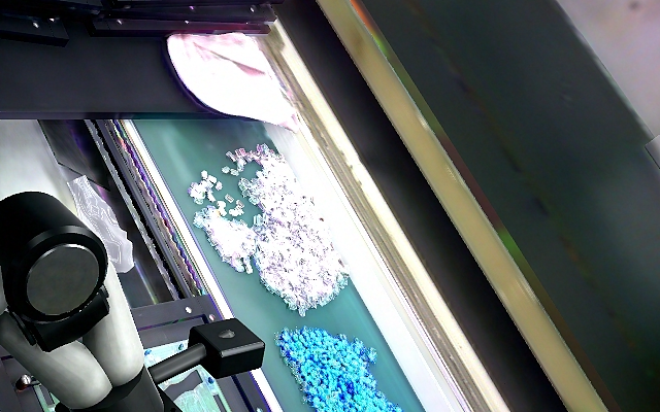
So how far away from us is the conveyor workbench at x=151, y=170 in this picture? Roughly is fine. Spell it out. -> One hundred six centimetres.
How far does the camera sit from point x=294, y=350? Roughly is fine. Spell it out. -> One hundred three centimetres.
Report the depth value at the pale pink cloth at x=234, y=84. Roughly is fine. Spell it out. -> One hundred sixteen centimetres.
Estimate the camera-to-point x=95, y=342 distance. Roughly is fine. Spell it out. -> Sixty-five centimetres.
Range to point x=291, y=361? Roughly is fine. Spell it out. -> One hundred two centimetres.
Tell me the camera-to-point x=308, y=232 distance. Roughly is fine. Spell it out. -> One hundred fourteen centimetres.
